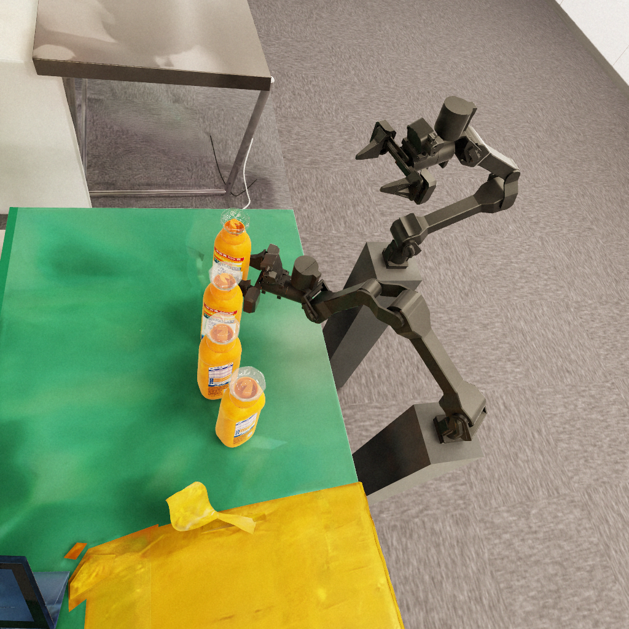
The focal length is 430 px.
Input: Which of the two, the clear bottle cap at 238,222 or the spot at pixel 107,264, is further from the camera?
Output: spot at pixel 107,264
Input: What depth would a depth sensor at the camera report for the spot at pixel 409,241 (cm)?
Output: 112.7
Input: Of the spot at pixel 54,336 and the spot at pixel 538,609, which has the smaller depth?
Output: spot at pixel 54,336
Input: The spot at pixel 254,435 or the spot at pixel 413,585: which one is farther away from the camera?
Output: spot at pixel 413,585
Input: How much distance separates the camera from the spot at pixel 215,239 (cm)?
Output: 98.5
